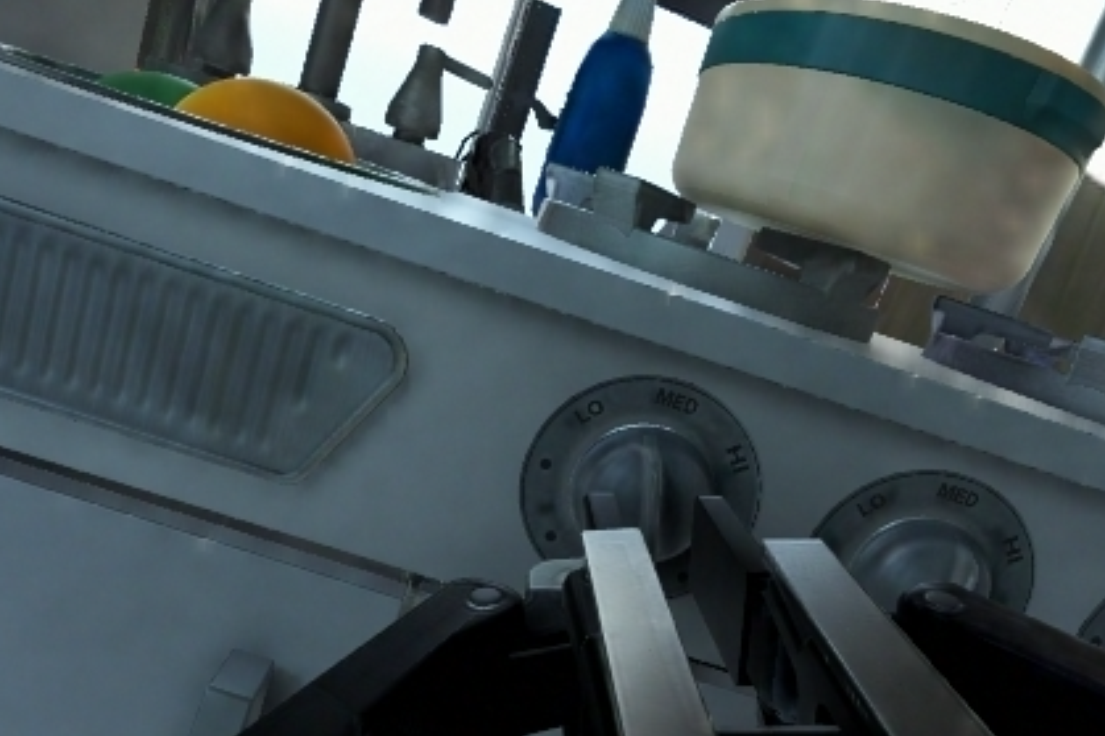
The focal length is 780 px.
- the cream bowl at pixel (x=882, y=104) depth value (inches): 8.1
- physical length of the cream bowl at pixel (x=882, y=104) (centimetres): 11.1
